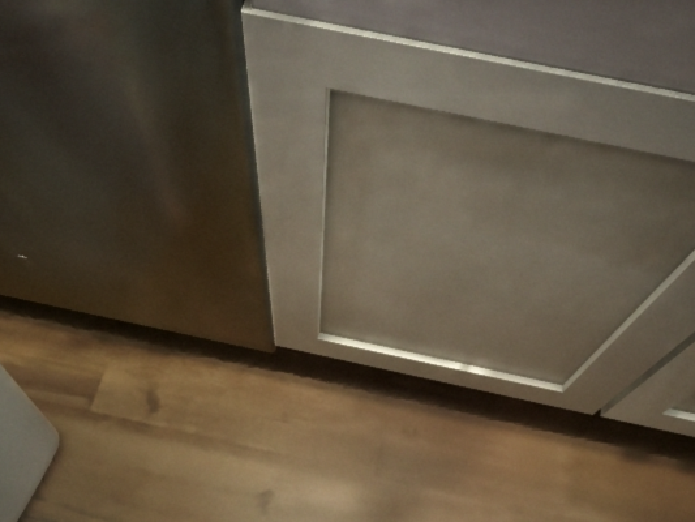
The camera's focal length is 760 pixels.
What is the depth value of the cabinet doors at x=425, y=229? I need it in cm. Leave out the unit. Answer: 67.1
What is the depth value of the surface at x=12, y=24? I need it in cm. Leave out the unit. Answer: 53.4
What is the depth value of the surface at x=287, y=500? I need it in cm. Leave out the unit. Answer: 101.9
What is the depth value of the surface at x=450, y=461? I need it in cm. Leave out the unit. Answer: 105.3
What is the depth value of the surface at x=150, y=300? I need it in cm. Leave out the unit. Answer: 94.1
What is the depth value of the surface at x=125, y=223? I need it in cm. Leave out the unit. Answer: 77.0
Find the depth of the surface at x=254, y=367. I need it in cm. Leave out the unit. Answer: 110.2
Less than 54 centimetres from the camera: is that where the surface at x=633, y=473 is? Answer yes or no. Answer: no
